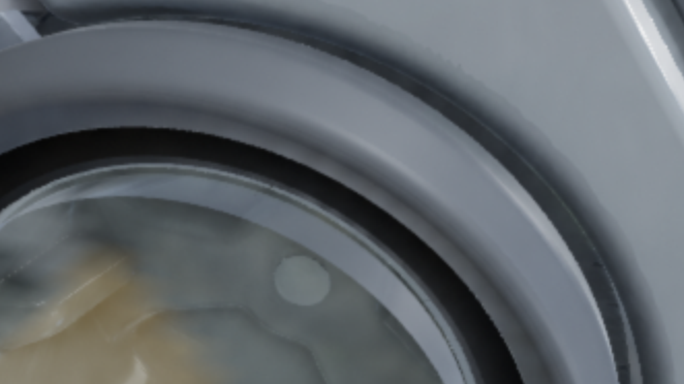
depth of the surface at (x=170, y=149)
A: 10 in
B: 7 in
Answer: B
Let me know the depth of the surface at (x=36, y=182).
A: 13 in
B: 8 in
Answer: B
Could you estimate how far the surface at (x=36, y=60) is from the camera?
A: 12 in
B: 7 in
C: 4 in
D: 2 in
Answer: B
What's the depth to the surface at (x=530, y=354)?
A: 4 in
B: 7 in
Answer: B
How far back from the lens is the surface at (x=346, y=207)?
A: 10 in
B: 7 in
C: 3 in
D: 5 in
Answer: B
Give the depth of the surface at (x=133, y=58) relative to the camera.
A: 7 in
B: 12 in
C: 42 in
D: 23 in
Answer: A
